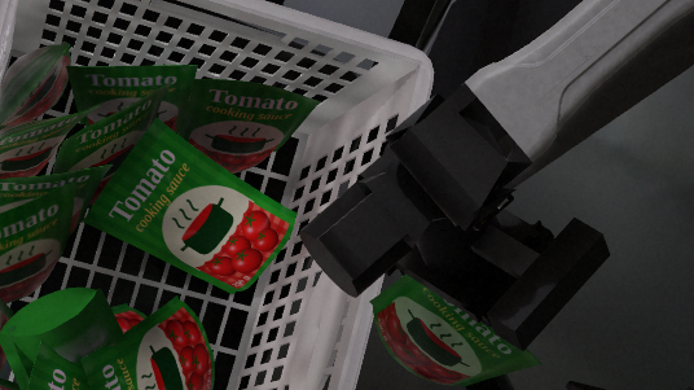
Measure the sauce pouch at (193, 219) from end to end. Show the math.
Actual size ≈ 16.4 cm
Edge pixels: (118, 168), (265, 268)
Size in the image = √((265 − 118)² + (268 − 168)²) = 178 px
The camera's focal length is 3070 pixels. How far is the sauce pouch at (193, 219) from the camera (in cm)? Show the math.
Depth = focal length × actual size / size in the image = 3070 × 16.4 / 178 = 282.9 cm
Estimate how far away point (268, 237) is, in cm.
272.2
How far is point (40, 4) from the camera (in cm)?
263.1
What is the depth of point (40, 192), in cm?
258.9
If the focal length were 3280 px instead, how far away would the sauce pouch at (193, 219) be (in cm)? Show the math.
Depth = focal length × actual size / size in the image = 3280 × 16.4 / 178 = 302.2 cm
